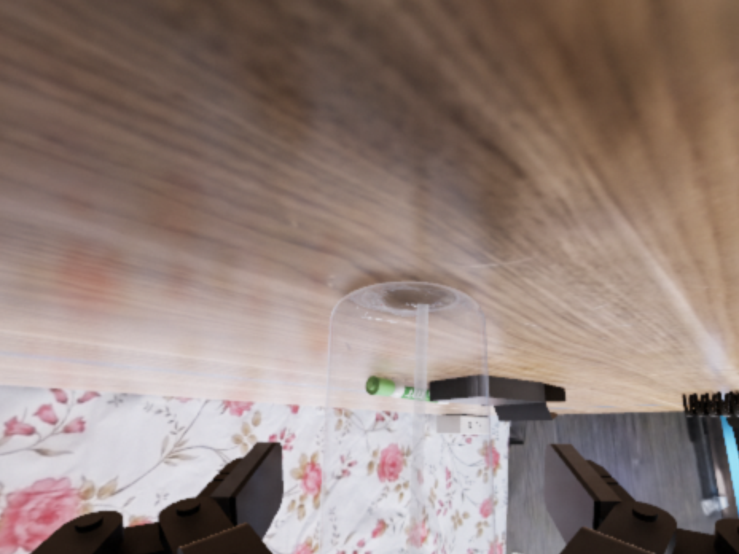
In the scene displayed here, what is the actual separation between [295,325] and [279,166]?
0.135m

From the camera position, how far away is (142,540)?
3.69 inches

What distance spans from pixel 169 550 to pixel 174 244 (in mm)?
80

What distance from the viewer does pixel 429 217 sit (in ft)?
0.360

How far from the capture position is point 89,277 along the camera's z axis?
0.525 feet

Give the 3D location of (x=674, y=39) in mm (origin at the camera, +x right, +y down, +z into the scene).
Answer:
(42, -32, 60)

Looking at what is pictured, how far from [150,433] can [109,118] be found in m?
0.627

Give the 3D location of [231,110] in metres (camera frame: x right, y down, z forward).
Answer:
(-0.022, -0.027, 0.078)

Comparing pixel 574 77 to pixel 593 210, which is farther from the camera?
pixel 593 210

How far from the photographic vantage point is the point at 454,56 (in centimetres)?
6.5

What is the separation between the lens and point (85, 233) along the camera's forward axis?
0.413ft

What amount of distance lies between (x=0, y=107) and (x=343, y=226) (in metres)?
0.067

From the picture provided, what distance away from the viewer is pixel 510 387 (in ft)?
1.262

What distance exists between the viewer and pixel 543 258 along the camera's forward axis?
13.1 cm

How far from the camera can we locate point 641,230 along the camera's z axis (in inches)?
4.38

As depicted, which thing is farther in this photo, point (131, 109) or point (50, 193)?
point (50, 193)

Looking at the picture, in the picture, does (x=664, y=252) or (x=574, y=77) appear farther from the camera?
(x=664, y=252)
